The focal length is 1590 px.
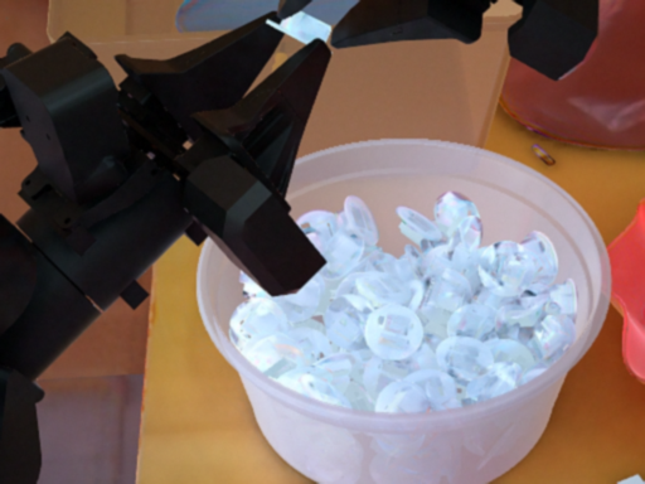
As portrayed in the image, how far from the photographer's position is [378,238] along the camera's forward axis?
990 millimetres

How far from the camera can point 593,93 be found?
43.76 inches

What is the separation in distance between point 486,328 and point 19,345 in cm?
33.8

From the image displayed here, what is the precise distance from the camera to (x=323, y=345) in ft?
3.026

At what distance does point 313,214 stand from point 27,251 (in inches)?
13.31

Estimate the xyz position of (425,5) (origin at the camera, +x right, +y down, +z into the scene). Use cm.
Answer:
(4.4, -10.1, 68.0)

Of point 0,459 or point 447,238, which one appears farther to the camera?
point 447,238

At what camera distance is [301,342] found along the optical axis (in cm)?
92.9

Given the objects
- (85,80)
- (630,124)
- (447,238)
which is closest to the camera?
(85,80)

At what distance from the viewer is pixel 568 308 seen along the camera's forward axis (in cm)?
92.5

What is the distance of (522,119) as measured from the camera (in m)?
1.139

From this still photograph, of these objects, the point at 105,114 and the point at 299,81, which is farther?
the point at 299,81

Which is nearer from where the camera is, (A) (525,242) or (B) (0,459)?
(B) (0,459)

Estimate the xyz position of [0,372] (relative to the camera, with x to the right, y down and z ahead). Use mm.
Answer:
(-132, 54, 654)

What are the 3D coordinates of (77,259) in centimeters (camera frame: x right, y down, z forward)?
(-10.7, 0.7, 69.3)

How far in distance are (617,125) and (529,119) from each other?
6.3 cm

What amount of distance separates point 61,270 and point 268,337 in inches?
8.92

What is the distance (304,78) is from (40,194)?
0.422ft

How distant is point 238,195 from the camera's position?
0.645m

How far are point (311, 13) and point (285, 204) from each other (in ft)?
1.766

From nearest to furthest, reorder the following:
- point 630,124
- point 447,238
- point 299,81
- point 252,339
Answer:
1. point 299,81
2. point 252,339
3. point 447,238
4. point 630,124

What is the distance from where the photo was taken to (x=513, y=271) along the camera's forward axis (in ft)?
3.154

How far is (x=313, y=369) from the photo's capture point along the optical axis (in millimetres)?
878
